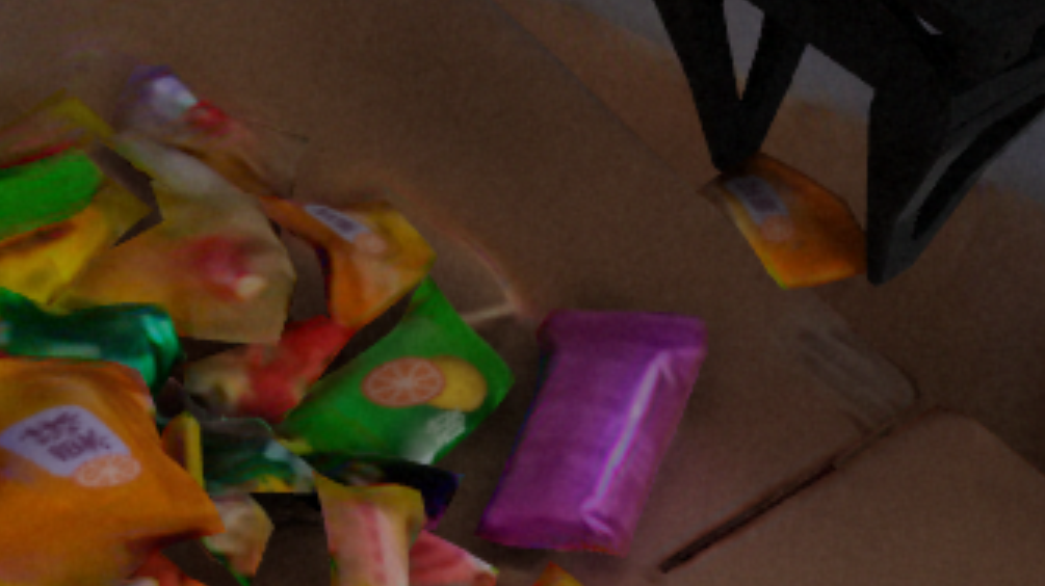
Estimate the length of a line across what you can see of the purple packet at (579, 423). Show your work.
Real span ≈ 3.8 cm
Endpoints: (529, 408), (667, 450)
Apparent span = √((667 - 529)² + (450 - 408)²) = 144 px
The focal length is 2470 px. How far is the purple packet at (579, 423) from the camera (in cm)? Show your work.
Distance from the camera = focal length · real span / apparent span = 2470 · 3.8 / 144 = 65.2 cm
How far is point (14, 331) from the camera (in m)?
0.608
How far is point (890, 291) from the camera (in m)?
1.408
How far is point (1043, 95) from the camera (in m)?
0.567
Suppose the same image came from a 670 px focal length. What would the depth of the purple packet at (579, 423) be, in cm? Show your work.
Distance from the camera = focal length · real span / apparent span = 670 · 3.8 / 144 = 17.7 cm
